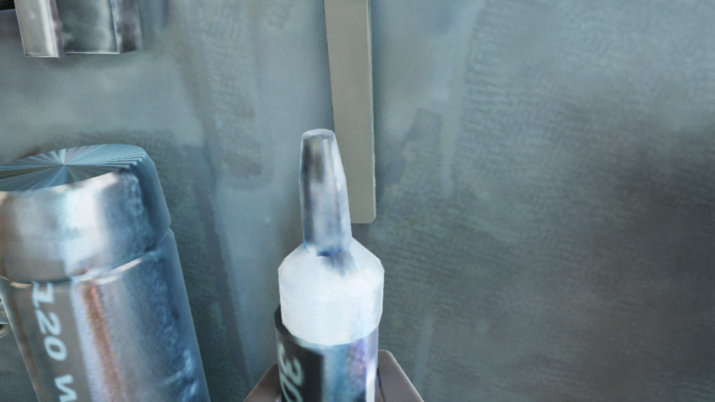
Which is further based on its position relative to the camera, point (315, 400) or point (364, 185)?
point (364, 185)

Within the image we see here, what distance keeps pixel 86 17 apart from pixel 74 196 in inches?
1.70

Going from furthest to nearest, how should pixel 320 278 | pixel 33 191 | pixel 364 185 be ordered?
pixel 364 185
pixel 33 191
pixel 320 278

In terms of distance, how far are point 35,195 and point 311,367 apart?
7.2 centimetres

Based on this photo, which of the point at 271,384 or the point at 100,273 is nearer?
the point at 271,384

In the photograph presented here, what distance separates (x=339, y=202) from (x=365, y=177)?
5.6 centimetres

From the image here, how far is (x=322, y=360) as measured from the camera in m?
0.09

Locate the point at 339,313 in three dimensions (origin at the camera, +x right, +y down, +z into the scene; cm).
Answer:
(-0.3, 1.7, 8.2)

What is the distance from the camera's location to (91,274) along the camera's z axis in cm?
12.2

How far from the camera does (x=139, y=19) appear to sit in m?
0.13

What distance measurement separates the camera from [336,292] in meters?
0.08

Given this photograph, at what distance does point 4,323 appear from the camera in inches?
6.77

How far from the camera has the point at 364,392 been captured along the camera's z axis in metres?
0.09

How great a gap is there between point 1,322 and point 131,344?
72mm

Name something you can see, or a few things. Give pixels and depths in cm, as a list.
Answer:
- thermal paste syringe [329, 315]: 8.2 cm

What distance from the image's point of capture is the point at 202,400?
6.10 inches

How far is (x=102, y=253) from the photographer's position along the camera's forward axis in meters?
0.12

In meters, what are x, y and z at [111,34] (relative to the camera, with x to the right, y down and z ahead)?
(-0.058, -0.039, 0.126)
